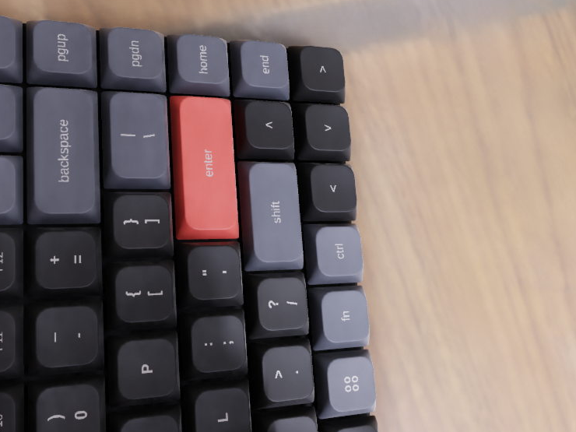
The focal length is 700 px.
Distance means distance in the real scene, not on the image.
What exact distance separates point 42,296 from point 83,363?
0.79 inches

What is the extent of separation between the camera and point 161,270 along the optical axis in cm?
18.6

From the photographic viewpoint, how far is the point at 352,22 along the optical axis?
246 millimetres

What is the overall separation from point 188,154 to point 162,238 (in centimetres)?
2.5

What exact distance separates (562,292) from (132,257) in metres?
0.158

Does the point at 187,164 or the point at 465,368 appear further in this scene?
the point at 465,368

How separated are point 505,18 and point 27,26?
178 millimetres

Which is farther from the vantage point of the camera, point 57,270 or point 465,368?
point 465,368

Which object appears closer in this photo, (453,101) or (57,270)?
(57,270)

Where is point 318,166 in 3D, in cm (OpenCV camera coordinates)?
(0.9, -1.5, 20.9)

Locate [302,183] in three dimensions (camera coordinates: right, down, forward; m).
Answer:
(0.004, -0.010, 0.210)

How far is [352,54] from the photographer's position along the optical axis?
0.798ft

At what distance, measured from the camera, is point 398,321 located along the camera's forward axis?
230mm

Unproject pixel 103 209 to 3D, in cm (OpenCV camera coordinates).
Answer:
(-5.0, -0.2, 19.2)

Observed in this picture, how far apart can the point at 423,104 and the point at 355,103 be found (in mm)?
27

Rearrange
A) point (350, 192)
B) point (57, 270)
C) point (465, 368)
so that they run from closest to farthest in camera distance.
1. point (57, 270)
2. point (350, 192)
3. point (465, 368)

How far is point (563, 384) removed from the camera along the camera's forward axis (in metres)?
0.247

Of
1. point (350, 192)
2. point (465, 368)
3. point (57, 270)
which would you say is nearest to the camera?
point (57, 270)

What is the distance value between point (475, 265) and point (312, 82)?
0.289 feet

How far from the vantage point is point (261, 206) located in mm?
200

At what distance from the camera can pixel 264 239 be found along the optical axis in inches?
7.81

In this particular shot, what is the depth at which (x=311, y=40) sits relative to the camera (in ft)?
0.783

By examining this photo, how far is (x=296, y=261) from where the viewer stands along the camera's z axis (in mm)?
201
